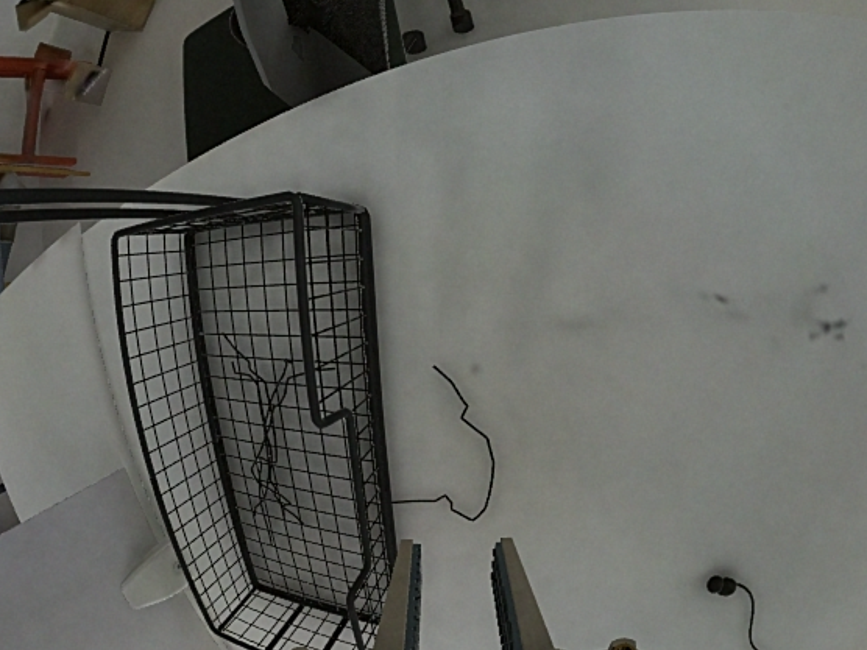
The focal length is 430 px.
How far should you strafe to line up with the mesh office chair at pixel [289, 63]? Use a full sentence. Laterally, the mesh office chair at pixel [289, 63] lies away from the gripper tips by 109 mm left.
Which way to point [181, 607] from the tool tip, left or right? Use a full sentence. To bring the tool in line with point [181, 607], nudge it left.
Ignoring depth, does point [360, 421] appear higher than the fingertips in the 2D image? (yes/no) Yes.
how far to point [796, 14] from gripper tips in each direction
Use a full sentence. The hand-frame displacement from the fingertips to point [796, 14] is 164 mm right, 238 mm up and 14 mm forward.
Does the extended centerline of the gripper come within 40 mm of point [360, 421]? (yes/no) no
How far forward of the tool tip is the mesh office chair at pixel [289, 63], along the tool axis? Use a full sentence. The gripper's remaining advance to be level with the mesh office chair at pixel [289, 63] is 149 mm.
